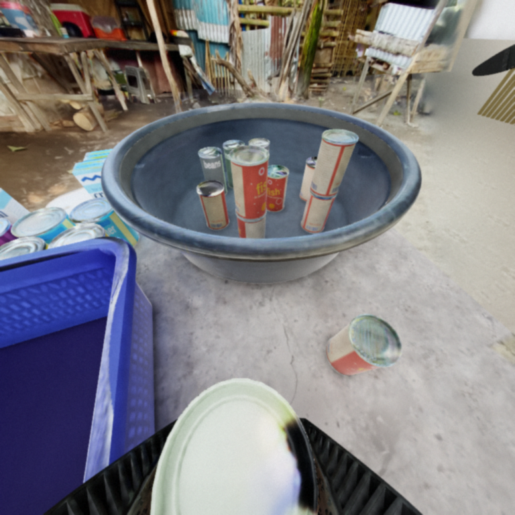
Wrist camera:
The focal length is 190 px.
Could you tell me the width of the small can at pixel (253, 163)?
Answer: 0.047 metres
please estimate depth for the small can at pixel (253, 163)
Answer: 0.219 metres
